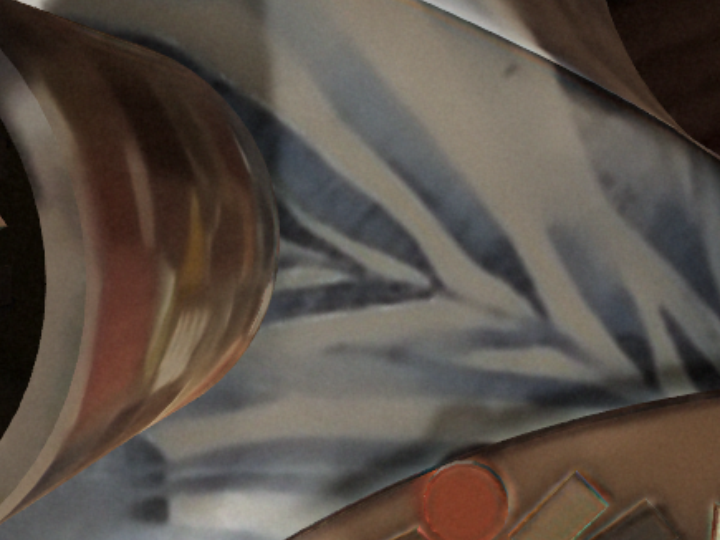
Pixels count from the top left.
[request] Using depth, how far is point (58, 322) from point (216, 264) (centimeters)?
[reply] around 4.8 centimetres
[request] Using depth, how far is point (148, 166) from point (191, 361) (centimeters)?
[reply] around 3.9 centimetres
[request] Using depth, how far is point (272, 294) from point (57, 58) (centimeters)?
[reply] around 8.5 centimetres
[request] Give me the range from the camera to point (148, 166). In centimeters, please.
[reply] around 14.4 centimetres
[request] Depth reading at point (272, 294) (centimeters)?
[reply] around 21.0 centimetres
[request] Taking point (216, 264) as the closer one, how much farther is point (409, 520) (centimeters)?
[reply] around 4.0 centimetres
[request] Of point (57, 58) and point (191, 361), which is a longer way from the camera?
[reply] point (191, 361)
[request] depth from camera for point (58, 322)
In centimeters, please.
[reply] around 12.2 centimetres
